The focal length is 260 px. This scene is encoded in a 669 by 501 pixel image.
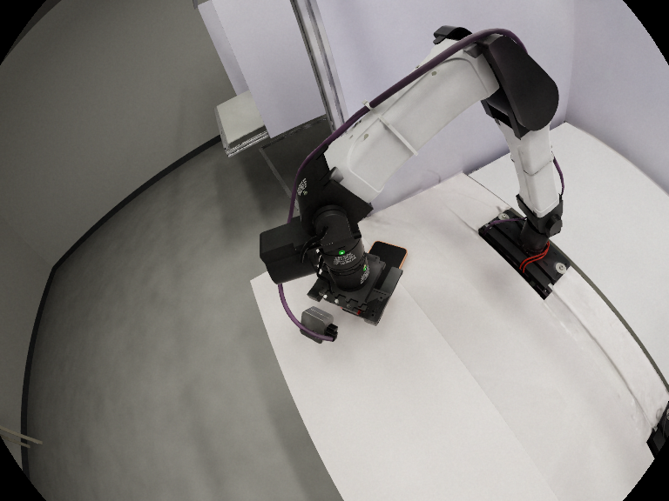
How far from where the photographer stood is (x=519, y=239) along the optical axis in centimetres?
45.2

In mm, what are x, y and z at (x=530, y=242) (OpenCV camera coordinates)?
(388, -16, 420)

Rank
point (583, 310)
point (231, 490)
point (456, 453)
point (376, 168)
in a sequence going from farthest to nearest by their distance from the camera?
1. point (231, 490)
2. point (583, 310)
3. point (456, 453)
4. point (376, 168)

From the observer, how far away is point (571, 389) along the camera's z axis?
267mm

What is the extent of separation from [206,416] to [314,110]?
5.625ft

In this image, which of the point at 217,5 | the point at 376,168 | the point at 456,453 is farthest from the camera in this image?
the point at 217,5

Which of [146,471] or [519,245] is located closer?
[519,245]

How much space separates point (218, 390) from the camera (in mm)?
1181

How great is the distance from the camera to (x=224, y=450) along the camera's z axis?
3.160 ft

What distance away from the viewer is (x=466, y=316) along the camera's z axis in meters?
0.412

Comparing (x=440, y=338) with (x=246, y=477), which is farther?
(x=246, y=477)

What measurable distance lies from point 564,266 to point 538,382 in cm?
24.2

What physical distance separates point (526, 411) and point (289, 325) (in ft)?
1.481

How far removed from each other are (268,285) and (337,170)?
1.286 feet

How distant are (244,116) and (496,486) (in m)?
1.842

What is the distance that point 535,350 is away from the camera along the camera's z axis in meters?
0.333

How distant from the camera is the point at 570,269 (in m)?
0.397

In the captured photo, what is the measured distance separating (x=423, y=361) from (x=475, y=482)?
22.5 centimetres

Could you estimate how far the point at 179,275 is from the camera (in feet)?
5.944

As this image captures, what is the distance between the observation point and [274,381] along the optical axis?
1.164m

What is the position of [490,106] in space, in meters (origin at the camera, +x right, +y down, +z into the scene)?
(0.184, -0.170, 0.240)

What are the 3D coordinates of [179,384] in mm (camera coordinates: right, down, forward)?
(-920, 801, 1238)
